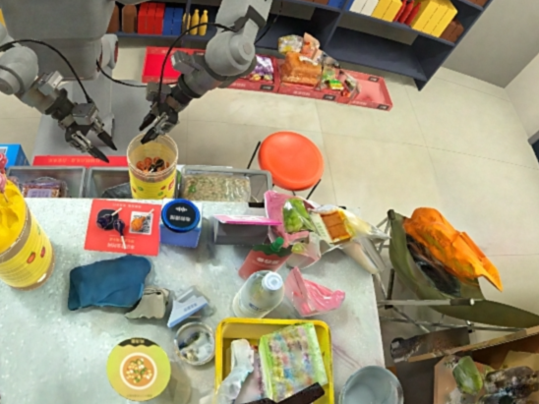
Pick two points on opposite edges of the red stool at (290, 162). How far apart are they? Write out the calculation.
Actual size ≈ 31.1 cm
Edge pixels: (255, 147), (321, 176)
Size in the image = sqrt((321 - 255)^2 + (176 - 147)^2) = 72 px
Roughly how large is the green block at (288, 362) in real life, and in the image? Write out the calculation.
Actual size ≈ 10.5 cm
Edge pixels: (261, 369), (320, 354)
Size in the image = sqrt((320 - 261)^2 + (369 - 354)^2) = 61 px
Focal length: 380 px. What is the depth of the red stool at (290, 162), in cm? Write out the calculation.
Depth = focal length * actual size / size in the image = 380 * 31.1 / 72 = 164.1 cm
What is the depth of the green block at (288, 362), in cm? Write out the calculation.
Depth = focal length * actual size / size in the image = 380 * 10.5 / 61 = 65.4 cm
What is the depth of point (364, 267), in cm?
88.0
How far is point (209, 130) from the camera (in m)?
2.04
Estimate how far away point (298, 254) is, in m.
0.76
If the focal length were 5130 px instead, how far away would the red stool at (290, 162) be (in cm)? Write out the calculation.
Depth = focal length * actual size / size in the image = 5130 * 31.1 / 72 = 2215.9 cm
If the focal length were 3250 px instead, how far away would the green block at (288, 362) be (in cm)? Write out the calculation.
Depth = focal length * actual size / size in the image = 3250 * 10.5 / 61 = 559.4 cm
